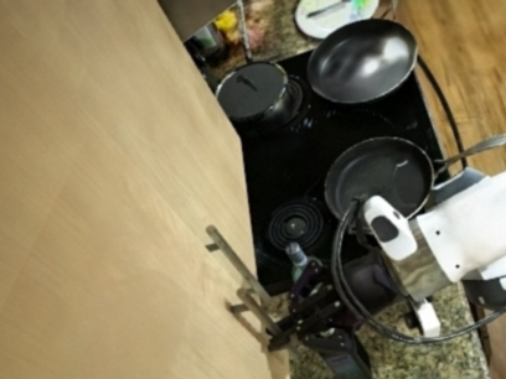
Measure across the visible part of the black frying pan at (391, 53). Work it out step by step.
Physical span ≈ 31.5 cm
Opposite edges: (312, 89), (414, 36)
Span in the image = sqrt((414 - 312)^2 + (89 - 36)^2) = 115 px
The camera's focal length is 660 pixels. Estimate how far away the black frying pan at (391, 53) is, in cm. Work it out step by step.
Distance = focal length * physical span / span in the image = 660 * 31.5 / 115 = 180.8 cm
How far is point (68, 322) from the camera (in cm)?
44.1
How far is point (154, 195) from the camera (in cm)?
61.4
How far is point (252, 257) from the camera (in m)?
1.026
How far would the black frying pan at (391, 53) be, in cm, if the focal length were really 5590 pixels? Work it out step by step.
Distance = focal length * physical span / span in the image = 5590 * 31.5 / 115 = 1531.2 cm
